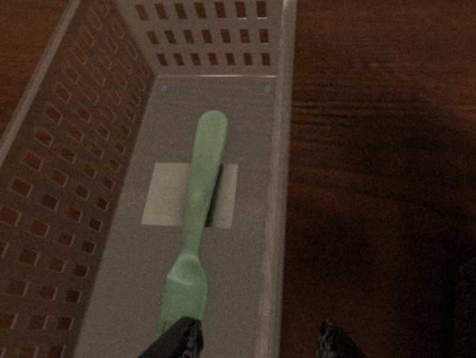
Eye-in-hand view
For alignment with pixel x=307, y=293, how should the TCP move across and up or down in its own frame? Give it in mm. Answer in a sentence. The alignment correction needed for pixel x=307, y=293 in the gripper's own frame is 24 mm right and 54 mm down.
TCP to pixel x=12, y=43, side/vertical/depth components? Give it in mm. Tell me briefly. 240 mm left, 85 mm up and 246 mm forward, gripper frame.
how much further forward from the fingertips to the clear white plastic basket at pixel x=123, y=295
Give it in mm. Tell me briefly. 87 mm ahead.
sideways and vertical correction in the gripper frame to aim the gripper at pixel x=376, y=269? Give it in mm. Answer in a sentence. To center pixel x=376, y=269 on the tool axis, the gripper moves 63 mm right and 43 mm down.
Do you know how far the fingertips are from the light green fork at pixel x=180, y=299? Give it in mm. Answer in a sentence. It's 109 mm.
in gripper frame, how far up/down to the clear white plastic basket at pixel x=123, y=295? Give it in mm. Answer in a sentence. The up/down offset of the clear white plastic basket at pixel x=123, y=295 from the tool axis, in the end effector's frame, is 58 mm down.
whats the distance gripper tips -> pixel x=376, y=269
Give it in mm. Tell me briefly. approx 122 mm
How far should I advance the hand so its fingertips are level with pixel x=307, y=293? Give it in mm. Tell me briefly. Something like 87 mm.
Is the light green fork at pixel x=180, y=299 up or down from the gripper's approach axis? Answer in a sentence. To aim directly at the light green fork at pixel x=180, y=299, the end effector must shift, in its own frame, down.
